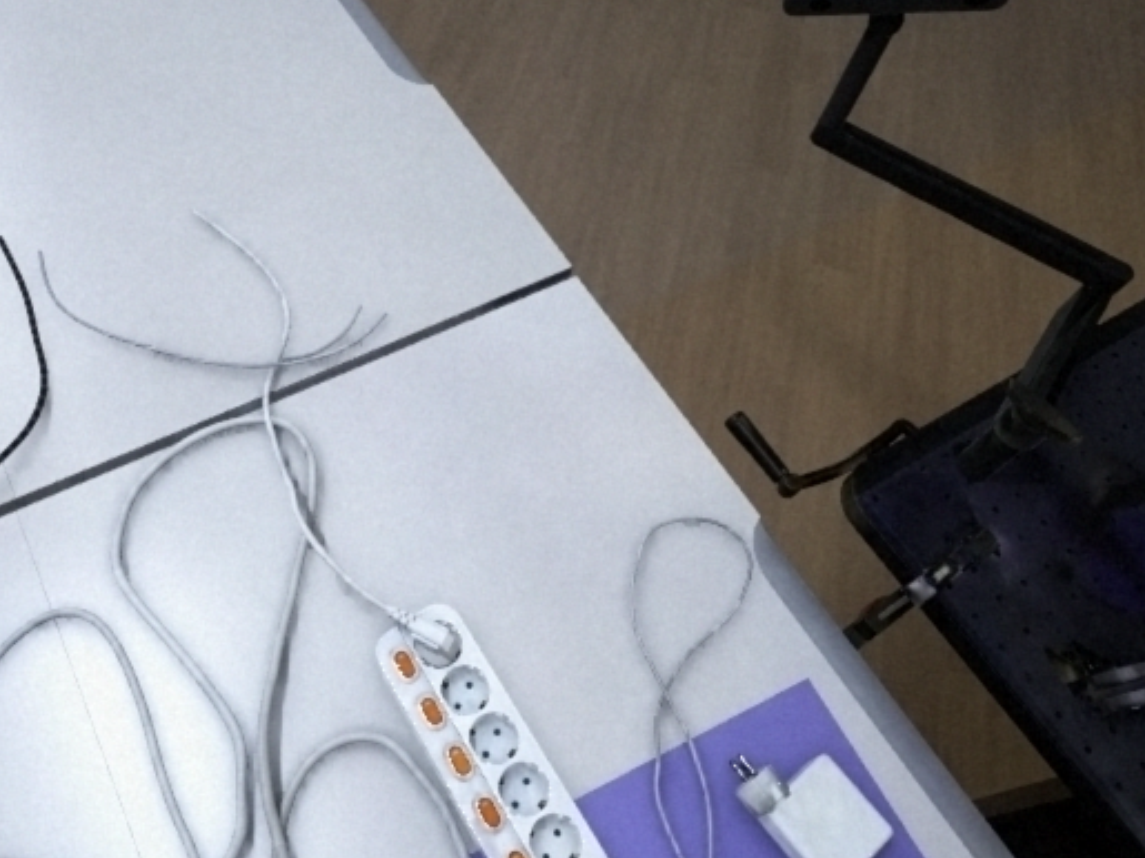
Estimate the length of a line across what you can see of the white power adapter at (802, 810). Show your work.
Actual size ≈ 7.6 cm
Opposite edges: (772, 837), (844, 774)
Size in the image = √((844 − 772)² + (837 − 774)²) = 96 px
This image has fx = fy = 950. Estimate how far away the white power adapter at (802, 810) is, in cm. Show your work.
Distance from the camera = focal length × actual size ÷ size in the image = 950 × 7.6 ÷ 96 = 75.2 cm
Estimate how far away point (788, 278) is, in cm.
198.3
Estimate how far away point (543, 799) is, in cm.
72.2
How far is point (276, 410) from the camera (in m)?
0.909
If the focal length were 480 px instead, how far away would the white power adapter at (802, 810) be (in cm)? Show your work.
Distance from the camera = focal length × actual size ÷ size in the image = 480 × 7.6 ÷ 96 = 38.0 cm
